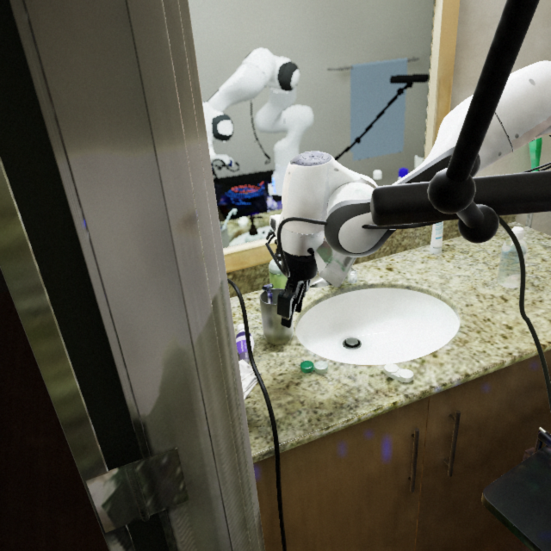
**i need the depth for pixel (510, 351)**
1.057 m

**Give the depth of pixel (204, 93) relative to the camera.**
1.120 m

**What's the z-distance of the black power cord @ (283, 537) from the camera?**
0.945 m

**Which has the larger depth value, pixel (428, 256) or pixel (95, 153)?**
pixel (428, 256)

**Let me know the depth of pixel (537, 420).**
1.228 m

